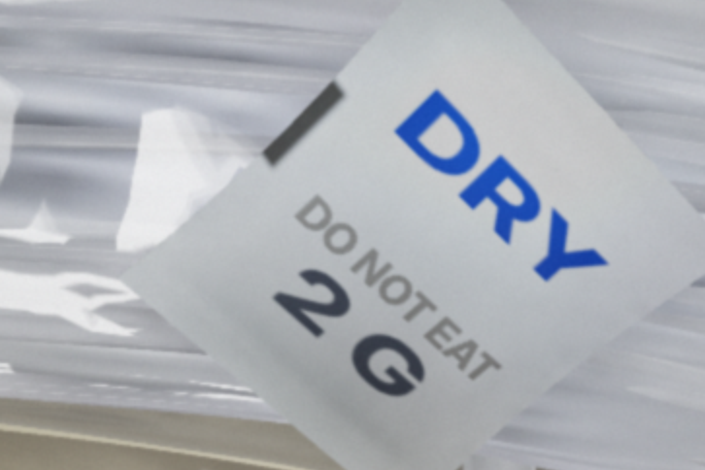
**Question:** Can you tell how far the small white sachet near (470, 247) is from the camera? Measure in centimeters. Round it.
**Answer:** Somewhere near 10 cm.

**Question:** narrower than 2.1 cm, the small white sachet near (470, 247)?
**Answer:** no

